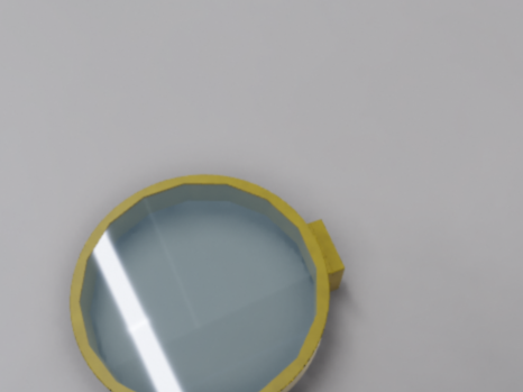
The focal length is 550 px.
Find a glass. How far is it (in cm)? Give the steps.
Pixel: (180, 257)
Endpoints: (72, 275), (314, 355)
Apparent size = sqrt((314 - 72)**2 + (355 - 275)**2) = 255 px
Real size ~ 9.3 cm
Depth = focal length * real size / apparent size = 550 * 9.3 / 255 = 20.1 cm
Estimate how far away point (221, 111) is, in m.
0.268
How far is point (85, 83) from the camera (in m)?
0.280
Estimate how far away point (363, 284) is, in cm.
22.4
